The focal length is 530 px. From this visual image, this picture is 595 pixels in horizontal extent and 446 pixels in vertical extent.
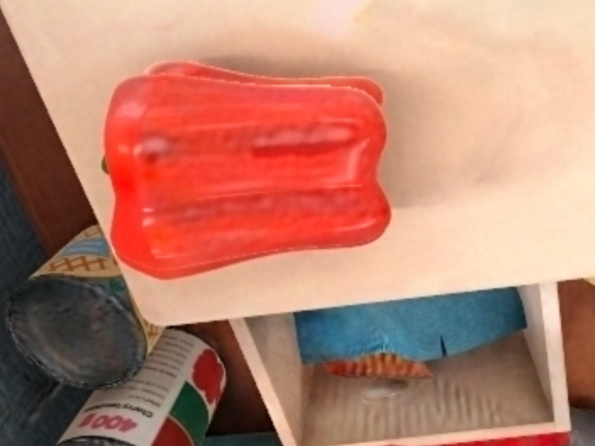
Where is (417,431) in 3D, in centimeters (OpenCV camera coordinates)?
(4.9, 8.4, 20.7)

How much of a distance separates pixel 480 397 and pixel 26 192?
9.57 inches

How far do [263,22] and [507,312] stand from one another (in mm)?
157

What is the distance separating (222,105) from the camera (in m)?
0.103

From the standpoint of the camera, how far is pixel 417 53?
12.7 centimetres

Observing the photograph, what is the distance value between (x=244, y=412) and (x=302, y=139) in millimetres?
270

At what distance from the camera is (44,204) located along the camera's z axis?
288 millimetres

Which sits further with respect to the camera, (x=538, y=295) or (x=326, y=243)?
(x=538, y=295)

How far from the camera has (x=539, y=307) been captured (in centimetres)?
17.5

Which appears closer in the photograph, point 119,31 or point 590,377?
point 119,31

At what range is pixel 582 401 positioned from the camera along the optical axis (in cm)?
29.0

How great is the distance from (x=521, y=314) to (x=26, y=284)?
8.49 inches

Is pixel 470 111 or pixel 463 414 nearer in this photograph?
pixel 470 111

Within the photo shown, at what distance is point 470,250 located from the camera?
14.8cm

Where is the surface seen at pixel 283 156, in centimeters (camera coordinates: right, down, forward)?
(-0.2, -1.3, 10.4)

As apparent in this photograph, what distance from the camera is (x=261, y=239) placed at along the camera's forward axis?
0.360 feet

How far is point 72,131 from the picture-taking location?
152 mm

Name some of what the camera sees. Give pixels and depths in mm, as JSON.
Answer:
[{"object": "red bell pepper", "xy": [170, 165], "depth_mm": 103}]
